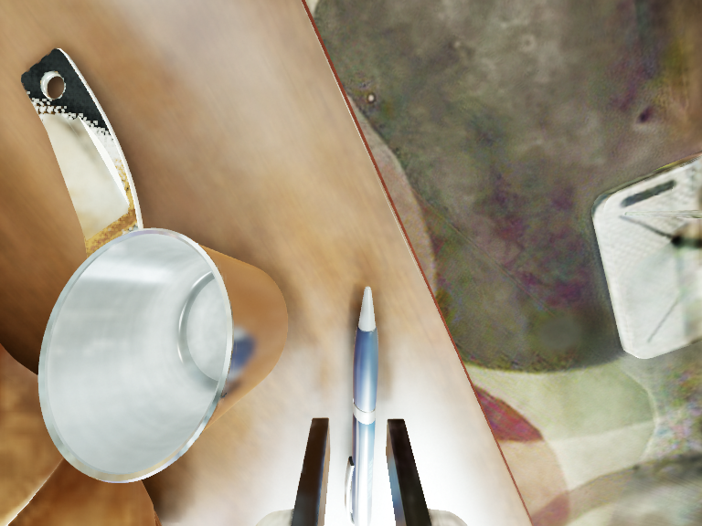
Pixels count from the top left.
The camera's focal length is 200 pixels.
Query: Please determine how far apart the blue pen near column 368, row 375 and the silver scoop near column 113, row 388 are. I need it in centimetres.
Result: 7.7 centimeters
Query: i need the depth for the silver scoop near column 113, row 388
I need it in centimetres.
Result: 5.7 centimeters
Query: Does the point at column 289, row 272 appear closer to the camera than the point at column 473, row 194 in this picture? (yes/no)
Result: yes
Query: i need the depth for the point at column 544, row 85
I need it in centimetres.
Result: 40.9 centimeters
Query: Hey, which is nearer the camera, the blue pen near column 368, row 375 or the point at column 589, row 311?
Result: the blue pen near column 368, row 375
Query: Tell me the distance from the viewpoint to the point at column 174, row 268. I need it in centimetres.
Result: 6.8 centimeters
